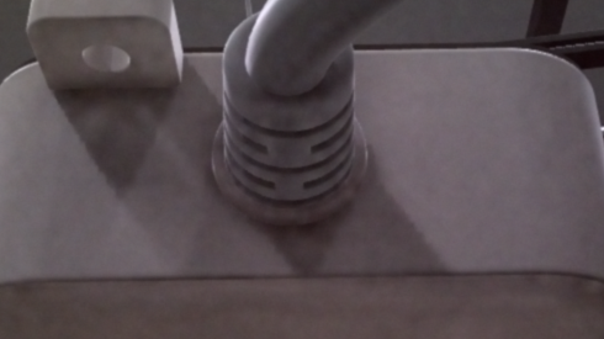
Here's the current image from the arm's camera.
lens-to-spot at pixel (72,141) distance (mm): 102
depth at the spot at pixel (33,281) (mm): 94
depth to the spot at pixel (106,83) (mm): 105
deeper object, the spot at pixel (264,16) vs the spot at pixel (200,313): spot at pixel (200,313)
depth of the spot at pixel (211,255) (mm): 95
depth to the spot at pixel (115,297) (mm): 95
